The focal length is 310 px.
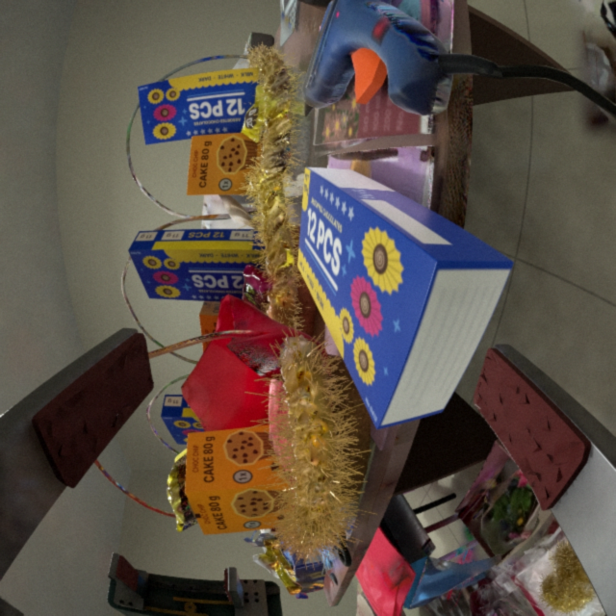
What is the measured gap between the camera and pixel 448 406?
105.1cm

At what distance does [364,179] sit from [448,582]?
978 mm

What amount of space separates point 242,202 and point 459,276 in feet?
1.755

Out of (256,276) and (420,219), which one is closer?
(420,219)

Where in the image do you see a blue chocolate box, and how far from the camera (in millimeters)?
(372, 269), 143 millimeters

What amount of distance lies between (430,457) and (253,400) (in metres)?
0.711

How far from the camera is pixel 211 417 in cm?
38.3

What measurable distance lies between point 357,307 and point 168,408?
39.5 centimetres

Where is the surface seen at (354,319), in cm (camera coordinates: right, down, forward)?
(2.5, 0.6, 16.8)

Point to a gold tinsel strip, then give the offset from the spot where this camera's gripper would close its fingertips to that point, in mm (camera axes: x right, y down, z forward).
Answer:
(302, 379), offset (-5, 34, 138)

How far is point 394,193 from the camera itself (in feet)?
0.589

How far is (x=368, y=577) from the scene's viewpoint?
757mm

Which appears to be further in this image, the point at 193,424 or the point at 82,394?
the point at 193,424

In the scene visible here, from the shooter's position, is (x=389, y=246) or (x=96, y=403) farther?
(x=389, y=246)

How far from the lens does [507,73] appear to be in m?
0.076

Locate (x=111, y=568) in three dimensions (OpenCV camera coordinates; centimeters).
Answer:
(-12.7, 16.8, 12.0)

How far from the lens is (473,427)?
0.929 metres

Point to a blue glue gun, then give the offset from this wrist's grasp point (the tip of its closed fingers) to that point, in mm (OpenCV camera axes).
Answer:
[371,43], offset (34, -165, 55)

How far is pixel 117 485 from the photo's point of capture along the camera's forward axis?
0.910 ft

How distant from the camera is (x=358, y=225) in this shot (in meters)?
0.153
